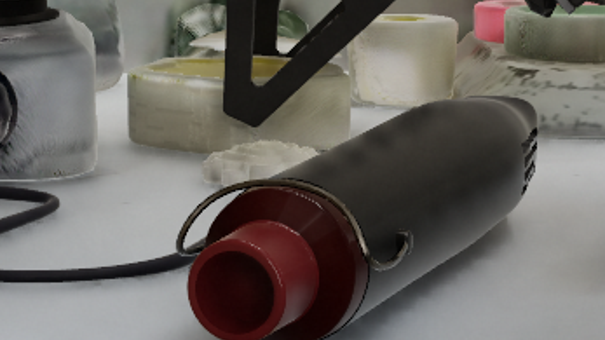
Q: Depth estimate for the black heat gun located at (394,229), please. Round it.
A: Around 54 cm.
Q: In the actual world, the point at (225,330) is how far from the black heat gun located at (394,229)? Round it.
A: Approximately 6 cm.
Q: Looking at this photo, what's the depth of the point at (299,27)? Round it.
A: Roughly 109 cm from the viewpoint.
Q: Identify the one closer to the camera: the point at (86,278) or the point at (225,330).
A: the point at (225,330)
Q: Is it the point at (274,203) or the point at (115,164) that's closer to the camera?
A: It looks like the point at (274,203) is nearer.
